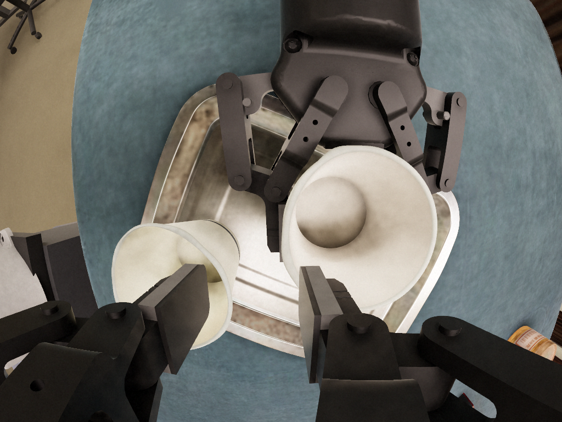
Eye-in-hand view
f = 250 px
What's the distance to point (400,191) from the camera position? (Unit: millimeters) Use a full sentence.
The scene depth at point (400,191) is 123mm.
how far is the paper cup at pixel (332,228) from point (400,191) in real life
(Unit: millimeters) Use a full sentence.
The estimated distance from the paper cup at pixel (332,228) to point (400,191) is 70mm.
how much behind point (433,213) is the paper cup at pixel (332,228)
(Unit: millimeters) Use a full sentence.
Along the optical axis, the paper cup at pixel (332,228) is offset behind point (433,213) by 83mm.
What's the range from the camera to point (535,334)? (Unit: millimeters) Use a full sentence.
Point (535,334) is at a depth of 192mm.
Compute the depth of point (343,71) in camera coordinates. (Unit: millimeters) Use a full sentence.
In camera coordinates, point (343,71) has a depth of 104mm.
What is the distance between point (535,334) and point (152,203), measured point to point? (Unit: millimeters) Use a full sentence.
From point (535,334) to point (152,203) it is 502mm.
